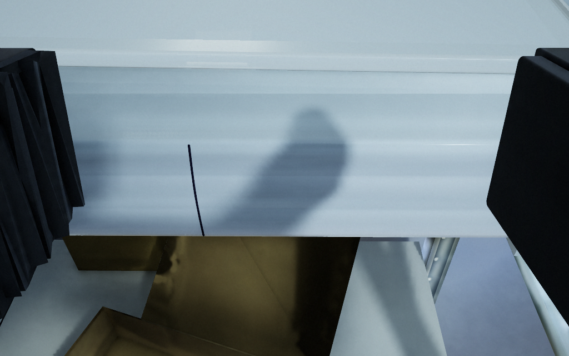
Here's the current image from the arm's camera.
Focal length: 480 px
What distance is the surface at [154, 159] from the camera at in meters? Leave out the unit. 0.156
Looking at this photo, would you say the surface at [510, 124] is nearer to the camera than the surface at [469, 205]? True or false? true
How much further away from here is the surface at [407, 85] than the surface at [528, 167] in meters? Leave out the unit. 0.107
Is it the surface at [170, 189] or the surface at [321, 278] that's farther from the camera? surface at [321, 278]
